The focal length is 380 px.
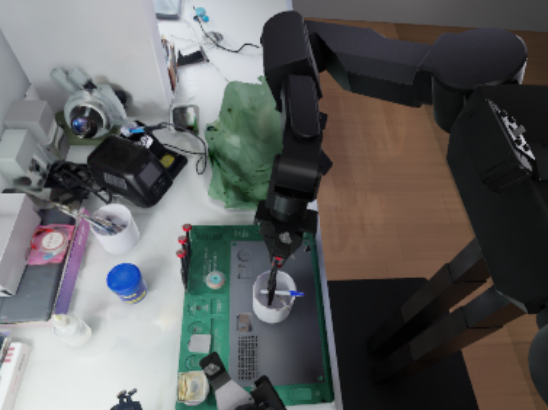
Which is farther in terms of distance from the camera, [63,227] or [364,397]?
[364,397]

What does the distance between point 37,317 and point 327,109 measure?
192.6 cm

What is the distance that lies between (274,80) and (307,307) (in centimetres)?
46.5

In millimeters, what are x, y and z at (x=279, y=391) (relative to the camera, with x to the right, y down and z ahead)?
(12, 359, 720)

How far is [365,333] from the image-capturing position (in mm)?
1316

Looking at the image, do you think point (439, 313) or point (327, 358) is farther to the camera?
point (439, 313)

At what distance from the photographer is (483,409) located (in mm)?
1411

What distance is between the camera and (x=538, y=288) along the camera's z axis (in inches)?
14.44

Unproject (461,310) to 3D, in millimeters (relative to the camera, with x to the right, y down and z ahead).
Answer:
(368, 206, 719)

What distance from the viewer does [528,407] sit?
142.1cm

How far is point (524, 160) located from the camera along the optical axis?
34.0cm

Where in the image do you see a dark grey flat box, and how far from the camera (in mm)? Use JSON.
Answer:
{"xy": [25, 301], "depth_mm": 745}

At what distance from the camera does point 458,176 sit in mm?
512

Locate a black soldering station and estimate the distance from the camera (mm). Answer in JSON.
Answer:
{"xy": [121, 175], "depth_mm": 868}

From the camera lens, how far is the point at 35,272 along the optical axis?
779 mm

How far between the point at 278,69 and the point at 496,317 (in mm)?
583

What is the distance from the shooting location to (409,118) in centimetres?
231.3

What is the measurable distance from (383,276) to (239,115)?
1.089 m

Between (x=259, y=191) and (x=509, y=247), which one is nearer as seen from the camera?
(x=509, y=247)
